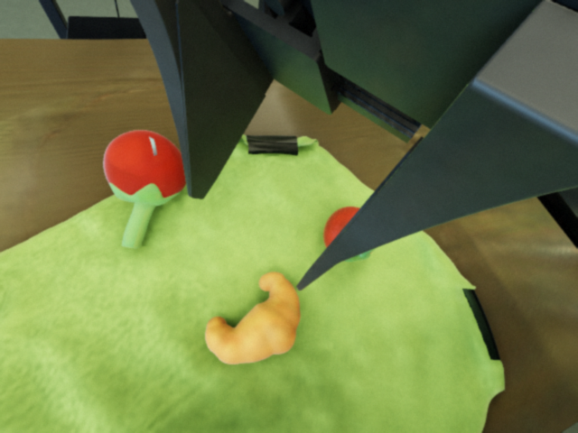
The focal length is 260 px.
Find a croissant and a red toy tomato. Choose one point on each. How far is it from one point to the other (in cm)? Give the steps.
Croissant: pixel (259, 325), depth: about 14.8 cm
Red toy tomato: pixel (152, 161), depth: about 16.0 cm
Offset in the image plane: about 11.6 cm
Depth offset = 16.0 - 14.8 = 1.2 cm
Distance = sqrt(offset in the image plane^2 + depth offset^2) = sqrt(11.6^2 + 1.2^2) = 11.7 cm
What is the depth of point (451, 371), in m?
0.179
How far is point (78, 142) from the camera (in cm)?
21.4
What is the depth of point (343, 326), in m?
0.182
